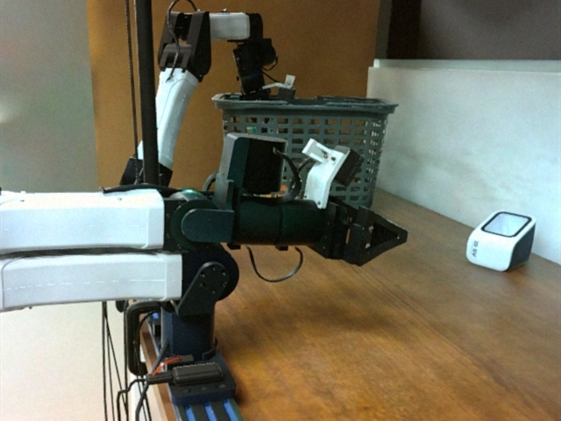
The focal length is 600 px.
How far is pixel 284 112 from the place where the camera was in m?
1.354

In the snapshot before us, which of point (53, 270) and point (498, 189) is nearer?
point (53, 270)

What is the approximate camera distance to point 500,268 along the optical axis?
110.8cm

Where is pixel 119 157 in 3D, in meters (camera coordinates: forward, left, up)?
(1.669, 0.449, 0.148)

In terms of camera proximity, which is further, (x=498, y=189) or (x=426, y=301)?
(x=498, y=189)

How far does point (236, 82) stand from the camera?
1.729m

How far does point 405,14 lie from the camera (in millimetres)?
1710

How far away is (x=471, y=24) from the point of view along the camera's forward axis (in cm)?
143.7

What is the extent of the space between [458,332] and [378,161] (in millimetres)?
681

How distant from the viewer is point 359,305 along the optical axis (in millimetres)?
935

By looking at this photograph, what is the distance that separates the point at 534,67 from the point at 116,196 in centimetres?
97.0

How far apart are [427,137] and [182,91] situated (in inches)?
27.56

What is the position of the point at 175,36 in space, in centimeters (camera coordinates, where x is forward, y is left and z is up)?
(118.8, 20.8, 34.6)

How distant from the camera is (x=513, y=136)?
1268 mm

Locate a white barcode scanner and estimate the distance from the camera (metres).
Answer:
[500, 236], 1.121 metres

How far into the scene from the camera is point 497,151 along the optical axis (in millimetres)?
1317

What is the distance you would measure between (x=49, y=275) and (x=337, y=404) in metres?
0.338

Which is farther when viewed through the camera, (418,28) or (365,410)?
(418,28)
